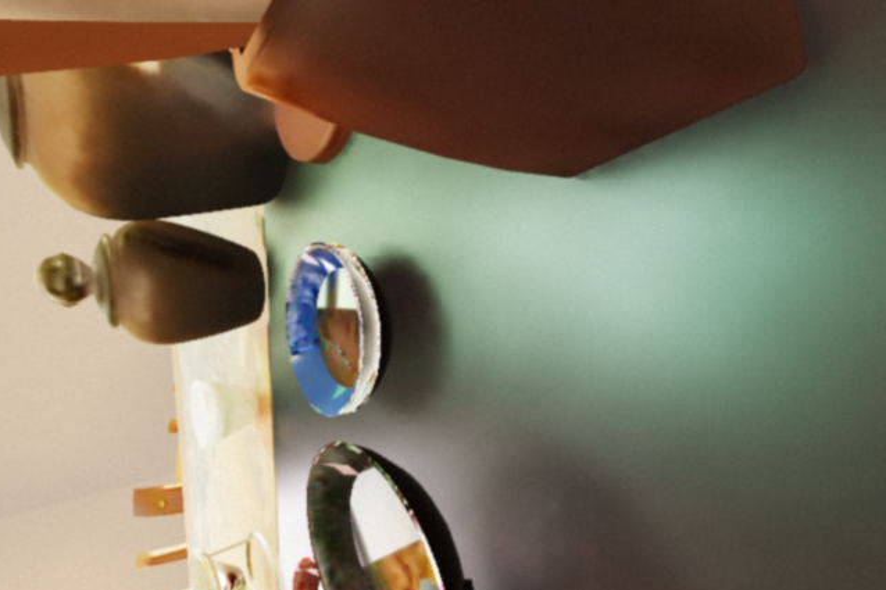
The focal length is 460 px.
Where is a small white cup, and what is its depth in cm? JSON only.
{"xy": [206, 418], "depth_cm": 39.5}
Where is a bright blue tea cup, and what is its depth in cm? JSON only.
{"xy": [317, 324], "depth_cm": 25.4}
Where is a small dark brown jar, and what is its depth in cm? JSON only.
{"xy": [184, 293], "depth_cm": 30.7}
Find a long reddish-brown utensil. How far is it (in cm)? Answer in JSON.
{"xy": [17, 52], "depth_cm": 7.0}
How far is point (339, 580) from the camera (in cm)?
17.8
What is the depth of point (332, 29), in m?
0.072
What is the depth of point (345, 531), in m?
0.181
